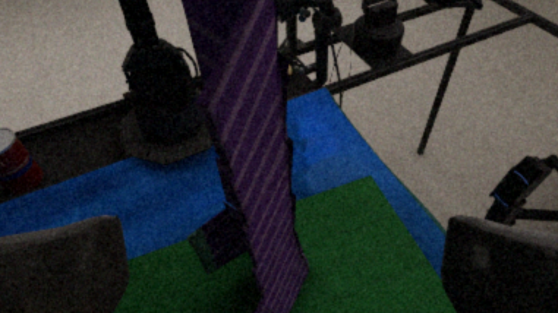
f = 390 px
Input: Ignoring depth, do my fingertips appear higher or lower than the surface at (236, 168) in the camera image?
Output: In the camera image, the fingertips appear lower than the surface at (236, 168).
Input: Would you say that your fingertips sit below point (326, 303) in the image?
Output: No.
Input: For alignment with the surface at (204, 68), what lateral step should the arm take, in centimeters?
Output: Looks like 6.0 cm left.
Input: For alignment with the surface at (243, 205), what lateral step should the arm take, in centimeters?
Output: Looks like 2.7 cm left.
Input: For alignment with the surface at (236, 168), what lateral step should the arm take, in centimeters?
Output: Looks like 2.7 cm left.
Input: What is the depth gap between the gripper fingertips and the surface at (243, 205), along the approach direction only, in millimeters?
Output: 145 mm ahead.
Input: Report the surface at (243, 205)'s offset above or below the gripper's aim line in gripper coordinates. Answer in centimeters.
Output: Move 7.1 cm down.
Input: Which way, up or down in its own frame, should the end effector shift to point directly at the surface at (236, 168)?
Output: Shift down.
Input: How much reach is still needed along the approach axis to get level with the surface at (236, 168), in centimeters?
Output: 12.2 cm along the approach axis.
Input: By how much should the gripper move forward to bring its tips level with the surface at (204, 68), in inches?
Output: It's 8.4 in.
